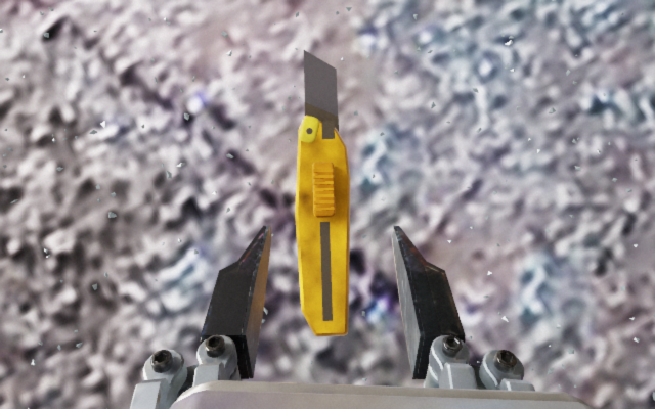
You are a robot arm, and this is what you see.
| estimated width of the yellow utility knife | 2.5 cm. |
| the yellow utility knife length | 13.4 cm. |
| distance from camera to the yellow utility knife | 20.7 cm. |
